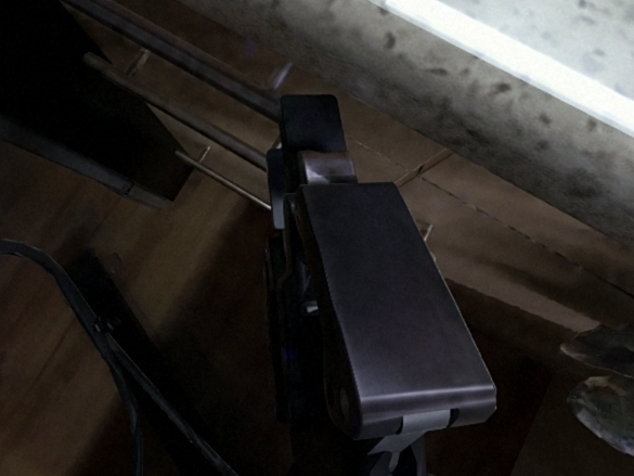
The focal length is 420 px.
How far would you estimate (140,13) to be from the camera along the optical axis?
237 millimetres

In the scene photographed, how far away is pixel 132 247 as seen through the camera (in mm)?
911

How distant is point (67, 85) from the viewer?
371mm

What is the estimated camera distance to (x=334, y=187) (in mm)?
110

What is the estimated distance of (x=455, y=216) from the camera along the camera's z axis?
0.30 meters

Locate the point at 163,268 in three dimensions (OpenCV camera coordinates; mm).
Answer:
(-349, 58, 916)

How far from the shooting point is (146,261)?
2.996 feet

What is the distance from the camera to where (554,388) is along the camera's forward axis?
0.86m

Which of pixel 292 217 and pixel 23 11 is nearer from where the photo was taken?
pixel 292 217

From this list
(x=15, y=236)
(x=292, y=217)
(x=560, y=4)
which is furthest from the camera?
(x=15, y=236)

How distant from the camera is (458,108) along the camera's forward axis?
0.10m

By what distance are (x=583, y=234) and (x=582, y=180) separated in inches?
5.59

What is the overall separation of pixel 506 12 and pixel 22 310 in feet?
3.51

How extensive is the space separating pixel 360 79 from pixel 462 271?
0.38m

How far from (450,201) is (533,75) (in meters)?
0.18

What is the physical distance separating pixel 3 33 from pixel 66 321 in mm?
768

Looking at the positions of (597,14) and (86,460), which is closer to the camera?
(597,14)

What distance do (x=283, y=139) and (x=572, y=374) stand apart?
75.0 centimetres

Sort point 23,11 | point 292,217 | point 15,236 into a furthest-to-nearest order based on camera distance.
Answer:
point 15,236 > point 23,11 > point 292,217

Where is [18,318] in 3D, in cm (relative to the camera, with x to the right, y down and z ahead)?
(-65.6, 16.7, 88.2)

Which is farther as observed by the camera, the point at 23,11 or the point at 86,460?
the point at 86,460

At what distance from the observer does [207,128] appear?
0.30 meters

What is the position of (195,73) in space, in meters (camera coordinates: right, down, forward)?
(-0.055, -0.074, 0.170)
